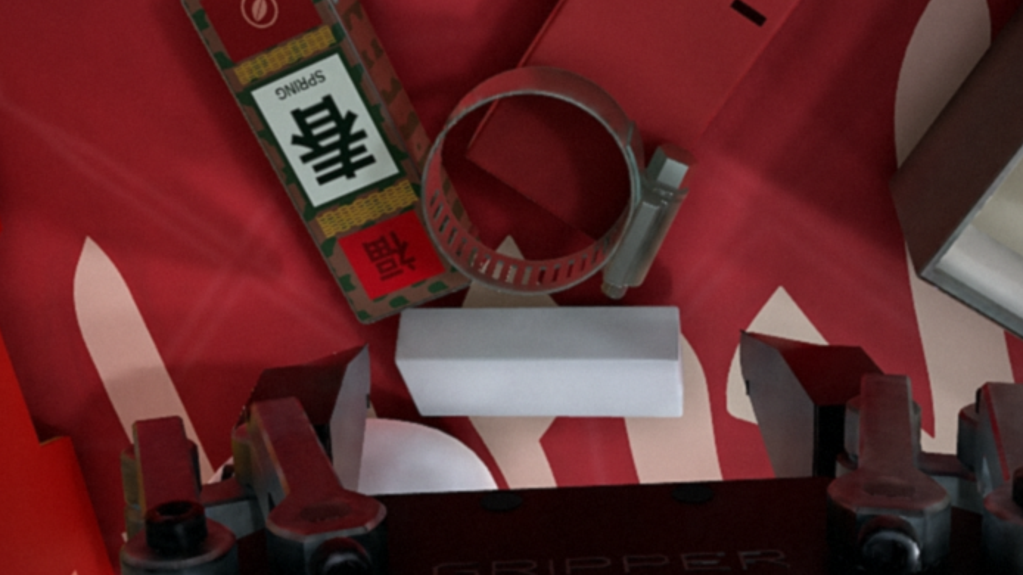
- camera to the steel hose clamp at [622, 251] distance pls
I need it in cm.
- 21.6 centimeters
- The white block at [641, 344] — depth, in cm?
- 23.3 centimeters
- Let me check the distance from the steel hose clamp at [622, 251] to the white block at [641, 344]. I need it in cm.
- 2.4 centimeters
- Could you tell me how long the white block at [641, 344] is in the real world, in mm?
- 51 millimeters
